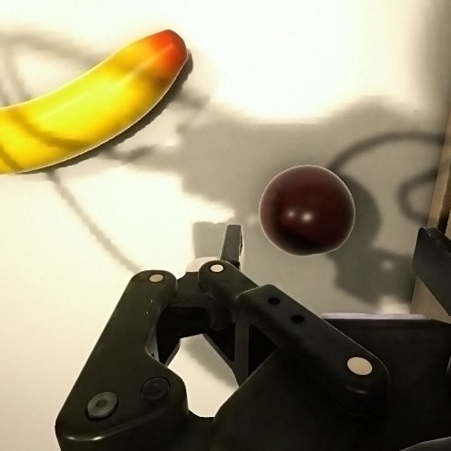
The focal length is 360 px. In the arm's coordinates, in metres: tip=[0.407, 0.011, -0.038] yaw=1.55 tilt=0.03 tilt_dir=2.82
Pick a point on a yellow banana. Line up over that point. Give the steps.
Yellow banana: at (117, 105)
Spot straight below the gripper: (319, 223)
Error right in the picture ≈ -0.103 m
Error up in the picture ≈ 0.056 m
Picture right, in the arm's axes = (cos(yaw), sin(yaw)) = (cos(1.55), sin(1.55)) = (0.021, 1.000)
Picture up, in the arm's axes = (-sin(yaw), cos(yaw)) = (-1.000, 0.021)
Move = error right × picture right + error up × picture up = -0.103 × (0.021, 1.000) + 0.056 × (-1.000, 0.021) = (-0.058, -0.102) m
New position = tip + move = (0.407, 0.011) + (-0.058, -0.102) = (0.349, -0.091) m
Distance to move = √((-0.058)² + (-0.102)²) = 0.117 m
Lined up to begin with (within 0.02 m)? 0.117 ≥ 0.02, so no
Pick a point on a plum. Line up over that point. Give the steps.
Plum: at (296, 198)
Spot straight below the gripper: (319, 223)
Error right in the picture ≈ -0.012 m
Error up in the picture ≈ 0.012 m
Picture right, in the arm's axes = (cos(yaw), sin(yaw)) = (cos(1.55), sin(1.55)) = (0.021, 1.000)
Picture up, in the arm's axes = (-sin(yaw), cos(yaw)) = (-1.000, 0.021)
Move = error right × picture right + error up × picture up = -0.012 × (0.021, 1.000) + 0.012 × (-1.000, 0.021) = (-0.012, -0.012) m
New position = tip + move = (0.407, 0.011) + (-0.012, -0.012) = (0.395, -0.001) m
Distance to move = √((-0.012)² + (-0.012)²) = 0.017 m
Lined up to begin with (within 0.02 m)? 0.017 < 0.02, so yes
